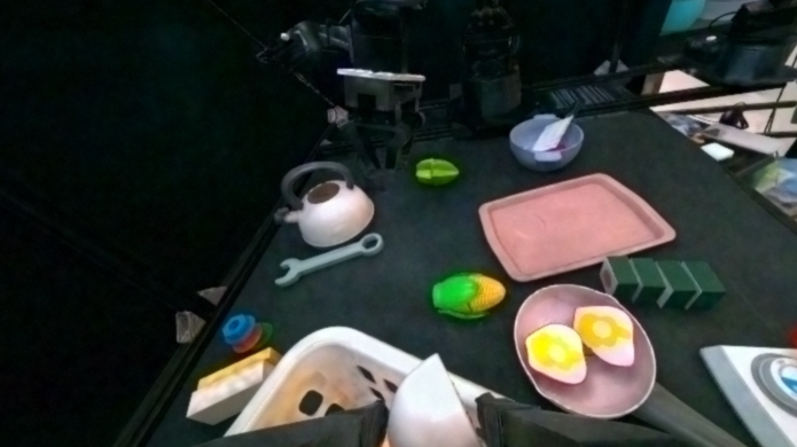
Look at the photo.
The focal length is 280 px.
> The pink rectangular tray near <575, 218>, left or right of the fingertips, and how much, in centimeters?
Right by 19.7 centimetres.
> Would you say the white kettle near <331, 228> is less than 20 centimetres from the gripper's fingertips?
Nope.
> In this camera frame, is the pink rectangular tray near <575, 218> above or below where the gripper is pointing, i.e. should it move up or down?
Up.
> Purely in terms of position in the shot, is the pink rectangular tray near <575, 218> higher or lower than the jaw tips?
Higher.
